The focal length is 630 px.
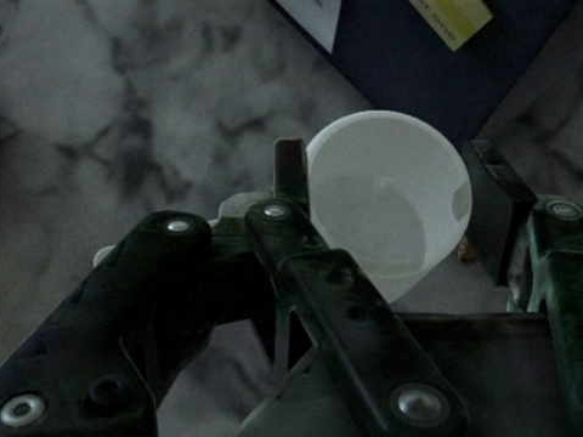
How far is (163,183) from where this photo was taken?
20.7 cm

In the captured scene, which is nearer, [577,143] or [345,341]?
[345,341]

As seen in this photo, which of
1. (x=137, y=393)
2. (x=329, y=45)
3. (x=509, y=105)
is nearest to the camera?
(x=137, y=393)

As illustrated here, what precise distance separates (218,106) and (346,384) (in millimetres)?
154

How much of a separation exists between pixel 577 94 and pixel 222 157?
0.128 meters

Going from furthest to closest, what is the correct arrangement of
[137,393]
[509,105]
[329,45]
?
1. [329,45]
2. [509,105]
3. [137,393]

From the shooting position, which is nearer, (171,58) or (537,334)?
(537,334)

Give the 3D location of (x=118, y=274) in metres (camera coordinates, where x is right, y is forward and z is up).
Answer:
(-0.028, 0.102, -0.009)

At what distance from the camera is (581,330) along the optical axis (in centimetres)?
8.8

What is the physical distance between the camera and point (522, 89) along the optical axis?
17.2cm

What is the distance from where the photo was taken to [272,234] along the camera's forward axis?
11.4cm

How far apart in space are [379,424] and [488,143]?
10.7 centimetres

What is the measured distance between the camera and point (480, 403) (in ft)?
0.275

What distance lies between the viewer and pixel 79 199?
0.203 meters

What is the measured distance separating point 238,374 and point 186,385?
0.052 feet

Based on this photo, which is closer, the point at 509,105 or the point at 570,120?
the point at 509,105

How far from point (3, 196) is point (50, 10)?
7.2 cm

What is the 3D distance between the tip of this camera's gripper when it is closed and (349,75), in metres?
0.060

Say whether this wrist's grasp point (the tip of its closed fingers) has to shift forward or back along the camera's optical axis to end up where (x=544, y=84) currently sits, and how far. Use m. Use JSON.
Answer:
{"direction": "forward", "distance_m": 0.024}

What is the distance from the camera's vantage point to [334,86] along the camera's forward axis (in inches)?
8.77

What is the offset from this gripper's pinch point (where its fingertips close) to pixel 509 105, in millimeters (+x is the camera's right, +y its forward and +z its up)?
(39, 9, 19)

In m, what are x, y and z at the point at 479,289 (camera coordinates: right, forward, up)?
(0.059, 0.203, -0.023)

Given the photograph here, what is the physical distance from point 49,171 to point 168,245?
4.47 inches

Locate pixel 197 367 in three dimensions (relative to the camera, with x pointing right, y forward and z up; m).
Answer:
(-0.028, 0.189, -0.045)

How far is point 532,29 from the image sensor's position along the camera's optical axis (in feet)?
0.459

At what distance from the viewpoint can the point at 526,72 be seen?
15.4cm

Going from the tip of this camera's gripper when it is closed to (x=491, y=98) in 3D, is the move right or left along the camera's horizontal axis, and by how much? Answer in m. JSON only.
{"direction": "right", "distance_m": 0.030}
